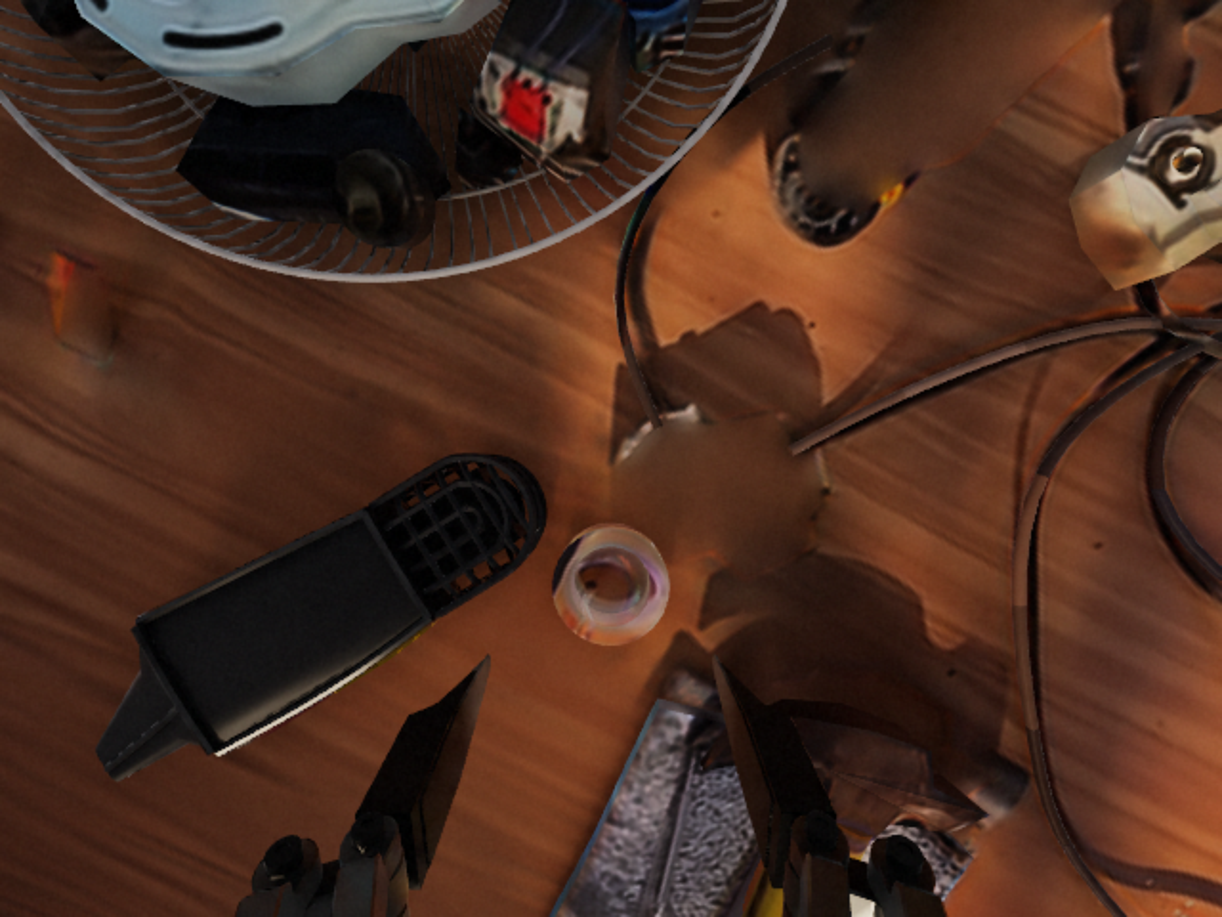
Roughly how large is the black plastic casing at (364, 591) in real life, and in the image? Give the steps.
Real span ≈ 20.2 cm
Edge pixels: (109, 724), (545, 498)
Span in pixels = sqrt((545 - 109)^2 + (724 - 498)^2) = 491 px
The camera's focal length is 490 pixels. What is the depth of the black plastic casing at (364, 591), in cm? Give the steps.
Distance = focal length * real span / span in pixels = 490 * 20.2 / 491 = 20.2 cm
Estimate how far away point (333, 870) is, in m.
0.09
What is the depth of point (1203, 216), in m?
0.20
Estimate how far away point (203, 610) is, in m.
0.19
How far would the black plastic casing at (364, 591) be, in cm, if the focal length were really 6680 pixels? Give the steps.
Distance = focal length * real span / span in pixels = 6680 * 20.2 / 491 = 274.8 cm
